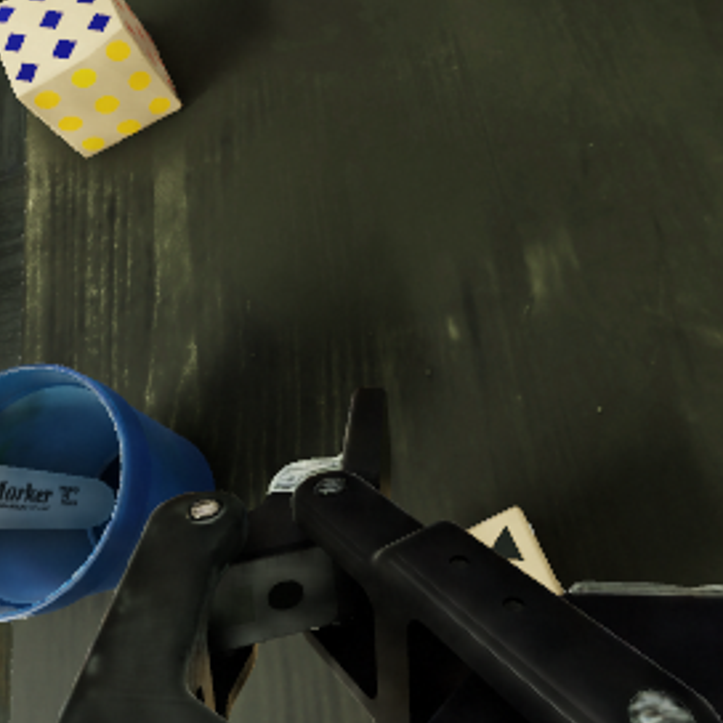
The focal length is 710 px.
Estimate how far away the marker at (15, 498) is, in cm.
23.7
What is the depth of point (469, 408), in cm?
27.7
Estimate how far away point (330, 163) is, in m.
0.331
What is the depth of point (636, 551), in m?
0.248
